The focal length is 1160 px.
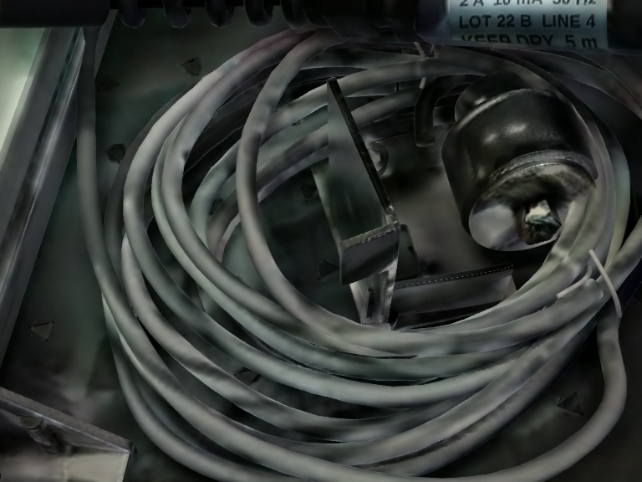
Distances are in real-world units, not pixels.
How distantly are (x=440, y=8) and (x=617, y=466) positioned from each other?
0.117m

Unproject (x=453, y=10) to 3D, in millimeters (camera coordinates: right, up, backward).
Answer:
(32, 55, -278)

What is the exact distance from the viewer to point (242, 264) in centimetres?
30.8

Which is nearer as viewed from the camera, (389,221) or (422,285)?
(389,221)

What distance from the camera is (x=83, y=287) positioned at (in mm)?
309

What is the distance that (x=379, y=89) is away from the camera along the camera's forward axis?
0.324m

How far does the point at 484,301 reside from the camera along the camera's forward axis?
11.54 inches

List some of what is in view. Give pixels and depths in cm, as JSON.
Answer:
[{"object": "coiled grey cable", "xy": [505, 339], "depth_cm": 26.1}]

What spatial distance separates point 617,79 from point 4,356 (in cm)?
17.8

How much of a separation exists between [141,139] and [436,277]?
0.092 meters

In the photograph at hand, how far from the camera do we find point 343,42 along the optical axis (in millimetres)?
312

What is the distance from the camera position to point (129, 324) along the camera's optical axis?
0.286 meters

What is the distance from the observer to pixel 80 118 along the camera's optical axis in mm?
317

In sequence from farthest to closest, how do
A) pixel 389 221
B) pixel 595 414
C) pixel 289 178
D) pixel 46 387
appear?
1. pixel 289 178
2. pixel 46 387
3. pixel 595 414
4. pixel 389 221

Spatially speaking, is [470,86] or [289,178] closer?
[470,86]

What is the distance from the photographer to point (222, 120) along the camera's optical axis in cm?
32.0

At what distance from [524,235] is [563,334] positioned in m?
0.026

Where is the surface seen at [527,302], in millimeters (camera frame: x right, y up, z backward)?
(47, -14, -266)
